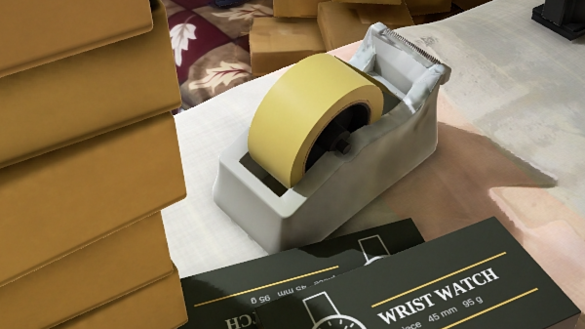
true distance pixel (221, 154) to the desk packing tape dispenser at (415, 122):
170 millimeters
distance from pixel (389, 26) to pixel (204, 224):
605 millimeters
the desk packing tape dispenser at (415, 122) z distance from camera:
588 millimeters
